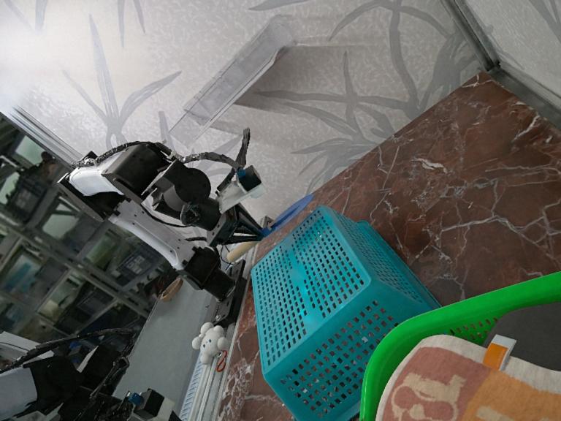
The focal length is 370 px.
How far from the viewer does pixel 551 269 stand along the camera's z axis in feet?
1.37

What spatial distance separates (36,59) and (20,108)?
0.542 feet

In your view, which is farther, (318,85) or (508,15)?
(318,85)

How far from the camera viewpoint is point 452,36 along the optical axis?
2.794 ft

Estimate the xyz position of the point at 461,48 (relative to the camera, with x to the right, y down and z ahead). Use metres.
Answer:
(0.417, -0.373, 0.863)

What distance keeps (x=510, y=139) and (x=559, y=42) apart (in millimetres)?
154

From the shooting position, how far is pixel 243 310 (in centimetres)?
88.1

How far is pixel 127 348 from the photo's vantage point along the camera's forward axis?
24.86 inches

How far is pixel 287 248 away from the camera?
0.68 meters

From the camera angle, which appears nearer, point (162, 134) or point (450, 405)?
point (450, 405)

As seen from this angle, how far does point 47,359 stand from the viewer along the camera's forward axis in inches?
22.76

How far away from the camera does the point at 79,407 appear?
0.58 m

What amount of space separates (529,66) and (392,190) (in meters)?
0.33

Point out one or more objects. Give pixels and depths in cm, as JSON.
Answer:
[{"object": "blue toy shovel", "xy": [241, 251], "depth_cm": 72.3}, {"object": "teal plastic basket", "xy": [400, 307], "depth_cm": 45.6}, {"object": "white plush toy", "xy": [212, 346], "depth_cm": 81.2}]

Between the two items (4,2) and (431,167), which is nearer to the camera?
(431,167)

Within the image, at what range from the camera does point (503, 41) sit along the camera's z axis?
2.389 feet

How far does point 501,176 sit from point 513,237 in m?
0.13

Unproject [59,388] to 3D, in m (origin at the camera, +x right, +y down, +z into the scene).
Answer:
(-0.334, 0.269, 0.566)
